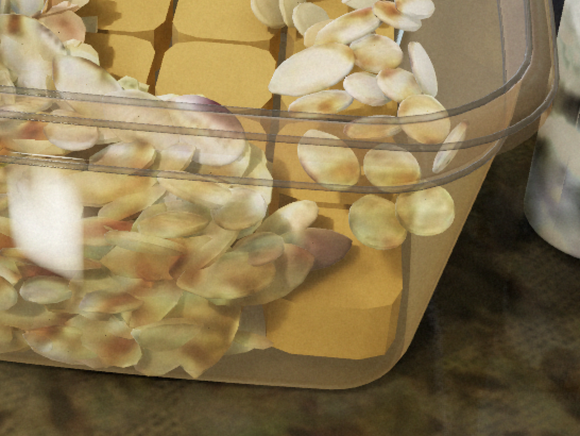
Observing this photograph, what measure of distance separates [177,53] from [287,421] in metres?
0.108

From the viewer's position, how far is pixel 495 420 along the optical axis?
24.5 cm

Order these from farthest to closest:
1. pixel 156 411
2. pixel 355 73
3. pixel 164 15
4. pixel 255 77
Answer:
pixel 164 15, pixel 255 77, pixel 355 73, pixel 156 411

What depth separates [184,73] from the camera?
0.999 feet

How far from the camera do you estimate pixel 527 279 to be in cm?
28.1

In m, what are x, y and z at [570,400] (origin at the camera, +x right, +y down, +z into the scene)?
(0.054, 0.035, 0.251)

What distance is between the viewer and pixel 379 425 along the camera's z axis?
24.2cm

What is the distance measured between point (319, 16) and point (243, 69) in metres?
0.024

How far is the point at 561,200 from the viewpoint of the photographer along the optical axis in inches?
11.10

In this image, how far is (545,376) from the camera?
25.6 centimetres

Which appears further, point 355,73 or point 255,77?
point 255,77

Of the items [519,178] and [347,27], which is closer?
[347,27]

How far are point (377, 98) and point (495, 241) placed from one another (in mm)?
53

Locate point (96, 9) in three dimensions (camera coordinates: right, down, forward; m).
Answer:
(-0.049, -0.053, 0.328)

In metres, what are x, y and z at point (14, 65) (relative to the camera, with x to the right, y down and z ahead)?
(-0.060, -0.033, 0.278)

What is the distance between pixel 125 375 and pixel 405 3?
3.88 inches

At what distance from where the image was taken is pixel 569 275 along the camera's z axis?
28.3 cm

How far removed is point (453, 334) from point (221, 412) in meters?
0.053

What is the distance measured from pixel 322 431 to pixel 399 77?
0.073 meters

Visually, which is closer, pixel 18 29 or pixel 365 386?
pixel 365 386

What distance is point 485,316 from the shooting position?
0.270 metres

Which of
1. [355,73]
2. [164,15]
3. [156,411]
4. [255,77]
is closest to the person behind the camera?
[156,411]

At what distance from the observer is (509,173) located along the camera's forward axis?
31.4cm
